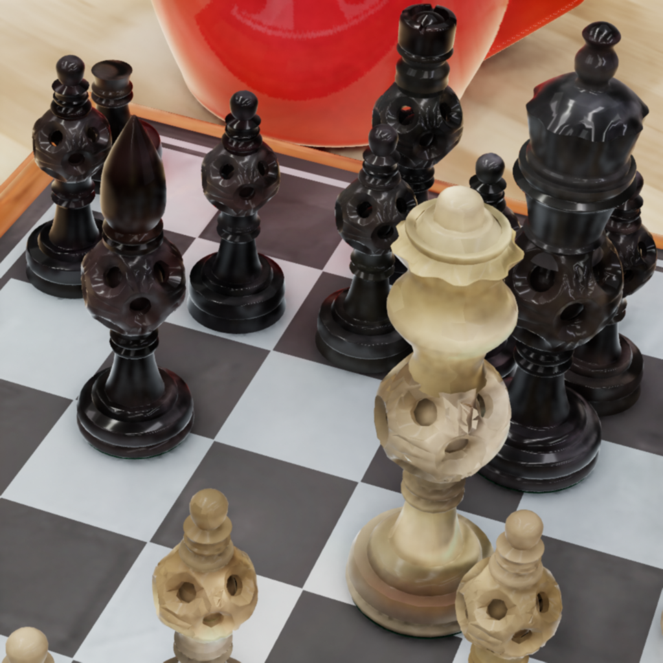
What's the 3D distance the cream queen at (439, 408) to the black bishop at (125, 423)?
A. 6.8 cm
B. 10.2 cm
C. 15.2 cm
B. 10.2 cm
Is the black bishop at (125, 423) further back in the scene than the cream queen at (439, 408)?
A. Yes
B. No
A. Yes
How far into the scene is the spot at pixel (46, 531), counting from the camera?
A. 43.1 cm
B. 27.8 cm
A. 43.1 cm
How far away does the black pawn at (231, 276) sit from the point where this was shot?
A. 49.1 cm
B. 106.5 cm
A. 49.1 cm
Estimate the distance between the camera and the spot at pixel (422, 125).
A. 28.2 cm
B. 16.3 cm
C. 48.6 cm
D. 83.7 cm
C. 48.6 cm
